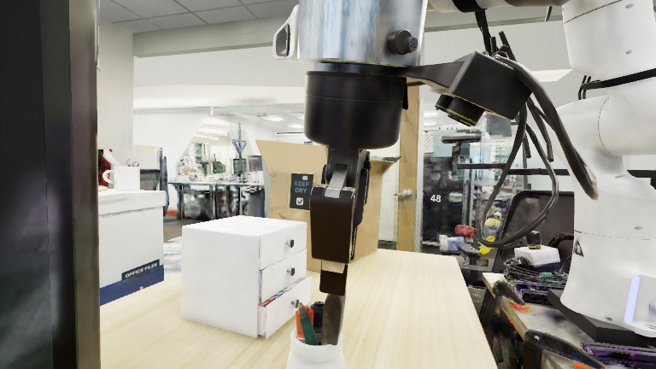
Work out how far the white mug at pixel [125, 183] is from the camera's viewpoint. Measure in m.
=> 1.004 m
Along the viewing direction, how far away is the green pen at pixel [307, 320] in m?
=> 0.294 m
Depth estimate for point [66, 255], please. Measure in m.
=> 0.103 m
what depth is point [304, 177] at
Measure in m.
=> 0.843 m
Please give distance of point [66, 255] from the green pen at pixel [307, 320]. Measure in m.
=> 0.228 m
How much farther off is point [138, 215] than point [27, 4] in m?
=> 0.865 m
